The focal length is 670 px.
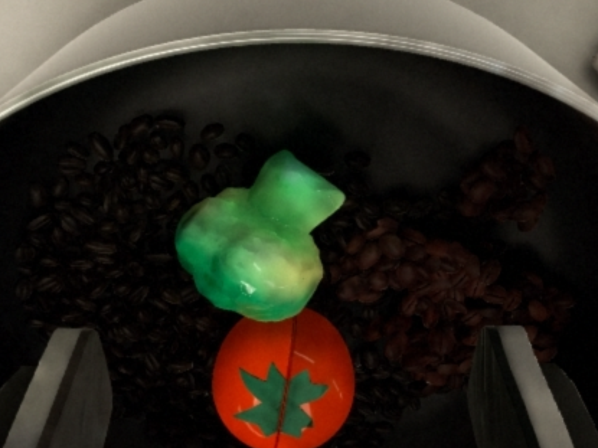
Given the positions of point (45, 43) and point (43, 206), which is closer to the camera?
point (45, 43)

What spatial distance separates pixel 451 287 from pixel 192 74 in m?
0.12

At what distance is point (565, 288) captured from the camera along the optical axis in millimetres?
267

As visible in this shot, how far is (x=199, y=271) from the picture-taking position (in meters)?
0.22

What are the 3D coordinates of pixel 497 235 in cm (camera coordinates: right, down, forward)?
(7.9, 0.5, 26.8)

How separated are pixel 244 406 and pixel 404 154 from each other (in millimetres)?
112

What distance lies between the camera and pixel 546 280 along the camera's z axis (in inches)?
10.67

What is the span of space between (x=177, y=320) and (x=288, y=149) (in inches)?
3.35

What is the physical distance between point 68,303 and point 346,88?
0.14 meters

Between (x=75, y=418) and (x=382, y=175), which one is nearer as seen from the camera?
(x=75, y=418)

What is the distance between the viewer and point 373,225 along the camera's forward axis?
256 mm

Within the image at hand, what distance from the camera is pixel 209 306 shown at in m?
0.28

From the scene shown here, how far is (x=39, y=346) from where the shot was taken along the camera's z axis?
0.28m

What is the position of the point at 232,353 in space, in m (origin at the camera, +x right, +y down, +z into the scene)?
(-0.025, 0.049, 0.250)

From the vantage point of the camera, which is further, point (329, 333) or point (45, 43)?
point (329, 333)

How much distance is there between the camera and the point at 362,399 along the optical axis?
0.988 feet

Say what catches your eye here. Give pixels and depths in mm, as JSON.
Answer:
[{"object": "green broccoli", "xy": [271, 270], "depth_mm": 208}]

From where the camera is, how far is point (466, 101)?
0.24m
